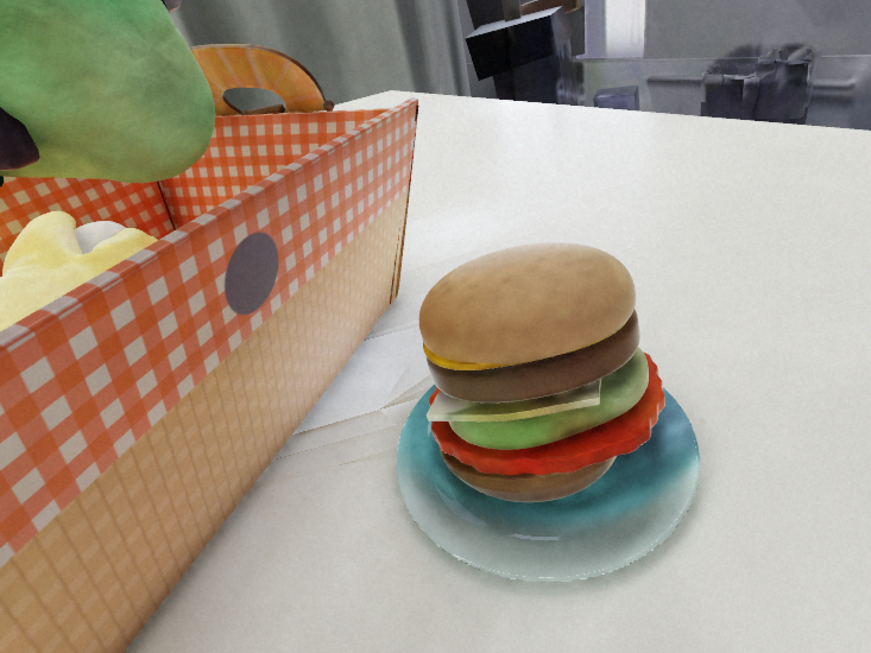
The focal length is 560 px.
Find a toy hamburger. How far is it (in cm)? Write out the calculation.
Location: (589, 291)
Edge pixels: (419, 324), (633, 281)
Span in pixels = sqrt((633 - 419)^2 + (324 - 281)^2) = 218 px
Physical span ≈ 6.4 cm
Distance = focal length * physical span / span in pixels = 560 * 6.4 / 218 = 16.4 cm
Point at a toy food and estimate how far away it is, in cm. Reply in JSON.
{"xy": [556, 425], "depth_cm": 15.8}
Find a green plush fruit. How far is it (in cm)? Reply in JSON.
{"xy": [52, 17], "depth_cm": 12.4}
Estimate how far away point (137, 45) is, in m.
0.143
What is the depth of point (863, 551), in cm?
15.1
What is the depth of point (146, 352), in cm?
13.6
